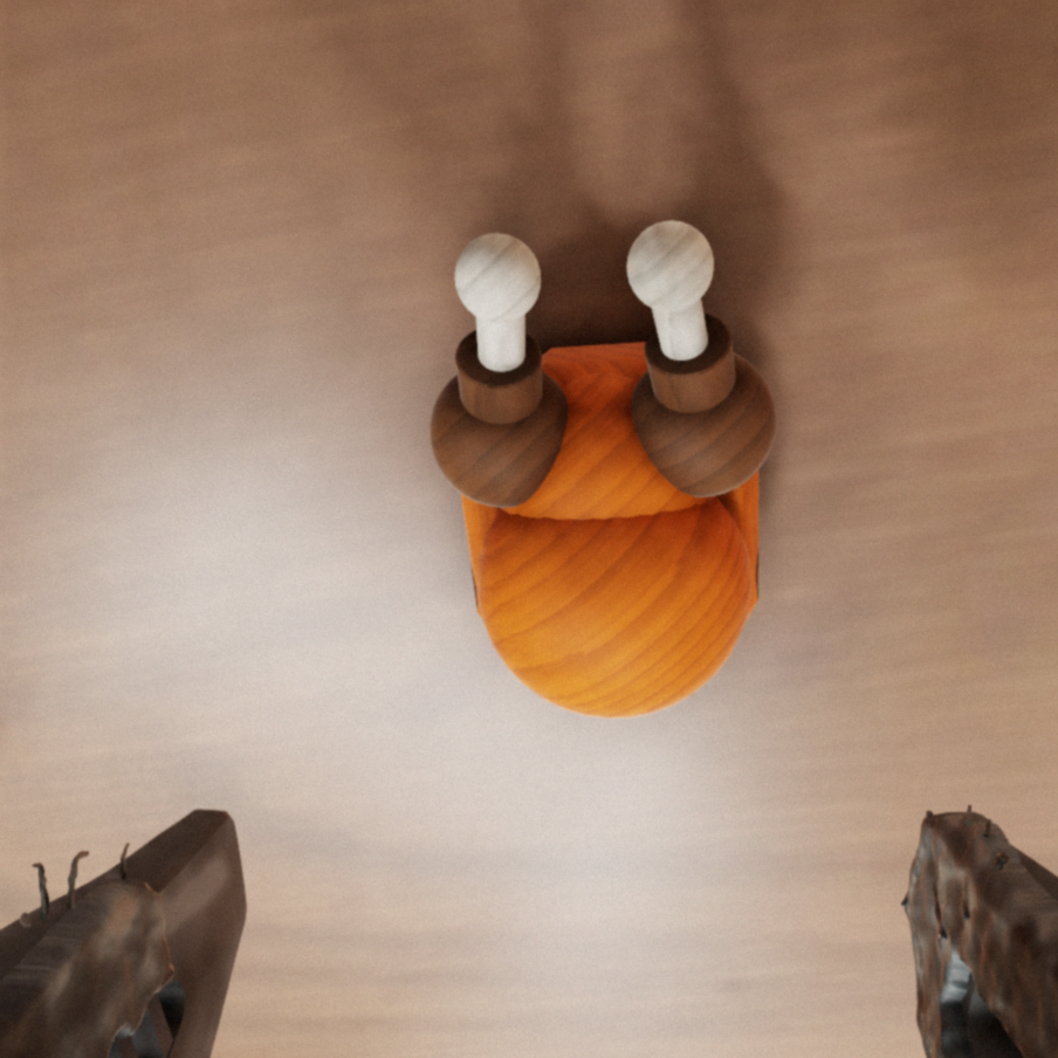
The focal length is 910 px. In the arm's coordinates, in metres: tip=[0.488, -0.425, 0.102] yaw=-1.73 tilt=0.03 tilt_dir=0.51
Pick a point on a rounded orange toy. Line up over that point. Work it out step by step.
Rounded orange toy: pixel (570, 593)
Where the gripper would land: (597, 684)
Gap right in the picture ~ -0.004 m
Gap up in the picture ~ 0.014 m
Picture right, in the arm's axes = (cos(yaw), sin(yaw)) = (cos(-1.73), sin(-1.73)) = (-0.159, -0.987)
Picture up, in the arm's axes = (-sin(yaw), cos(yaw)) = (0.987, -0.159)
Move = gap right * picture right + gap up * picture up = -0.004 * (-0.159, -0.987) + 0.014 * (0.987, -0.159) = (0.014, 0.002) m
Goal = tip + move = (0.488, -0.425) + (0.014, 0.002) = (0.502, -0.423) m
Length of the move = sqrt(0.014**2 + 0.002**2) = 0.014 m
Lined up before moving (within 0.02 m)? 0.014 < 0.02, so yes
